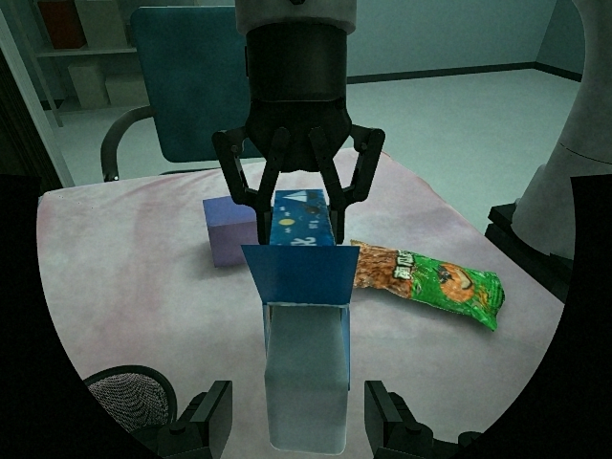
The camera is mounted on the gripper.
fingers -> the black mesh pen holder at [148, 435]: lateral, vertical, depth, in centimetres? Reply in plain English.
Approximately 13.8 centimetres to the left, 10.9 centimetres down and 17.0 centimetres forward.
Camera distance of the surface at [254, 352], in centimetres? Reply in plain English.
That's 40.1 centimetres.
What's the approach-axis offset to the surface at [423, 366] from the fingertips, in centimetres? Reply in plain English.
Still 23.1 centimetres.
distance gripper fingertips→the surface at [469, 362], in centimetres? Reply in plain English.
The fingertips are 30.4 centimetres from the surface at [469, 362].
Exercise: find the lateral displacement from the fingertips to the surface at [423, 366]. Answer in centimetres. Reply in plain English.
12.8 centimetres to the right or so.
In which lateral direction, left or right, does the surface at [254, 352] sit relative to the gripper? Reply in plain English.
It's left for the surface at [254, 352].
